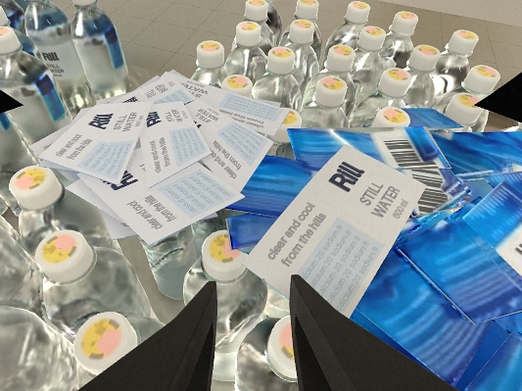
How far do I shift left or right to line up with the point at (375, 241)? Answer in a sentence.
The lateral offset of the point at (375, 241) from the gripper fingertips is 6.2 centimetres right.
Work out how far left or right the point at (45, 377) is from the claw. Answer in a sentence.
Measured left/right from the fingertips, the point at (45, 377) sits 13.5 centimetres left.
In 3D, how far are the fingertips from the point at (76, 312)? Answer in a sentence.
The gap from the gripper tips to the point at (76, 312) is around 14.5 centimetres.
What is the projected distance from the fingertips to the point at (45, 377) along the approach direction? Answer in a sentence.
Counting only the direction the gripper points, the point at (45, 377) is ahead of the jaw tips by 5.1 centimetres.
How far away along the pointing direction is the point at (375, 241) from the gripper fingertips? Answer in a sentence.
Ignoring sideways offset, the point at (375, 241) is ahead of the fingertips along the gripper's pointing direction by 4.4 centimetres.
Report the point at (45, 377)'s offset above or below the gripper's aim line in the end effector's frame. Answer in a sentence.
In the gripper's frame, the point at (45, 377) sits relative to its pointing line, up or down, at 11.5 centimetres down.
